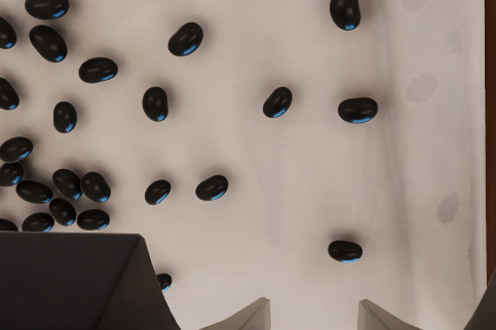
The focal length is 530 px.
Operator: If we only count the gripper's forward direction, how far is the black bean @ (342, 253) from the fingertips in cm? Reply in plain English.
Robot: The black bean @ (342, 253) is 0.9cm ahead.
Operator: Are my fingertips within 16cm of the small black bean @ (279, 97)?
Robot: Yep
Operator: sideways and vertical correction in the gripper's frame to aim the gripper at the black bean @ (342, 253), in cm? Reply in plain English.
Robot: You'd move 0.8cm right and 1.3cm up.
